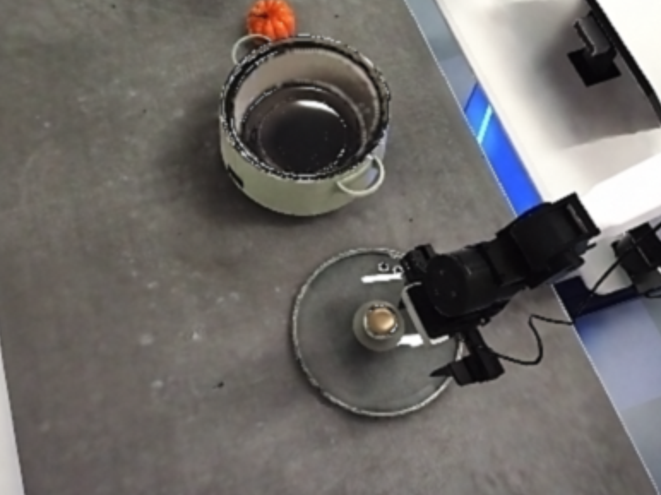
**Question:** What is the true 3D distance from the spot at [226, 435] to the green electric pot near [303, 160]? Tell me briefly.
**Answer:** Somewhere around 402 mm.

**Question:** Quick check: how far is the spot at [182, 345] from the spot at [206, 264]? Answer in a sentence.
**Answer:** The distance is about 122 mm.

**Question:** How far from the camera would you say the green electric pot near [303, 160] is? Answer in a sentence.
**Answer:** The camera is 1071 mm from the green electric pot near [303, 160].

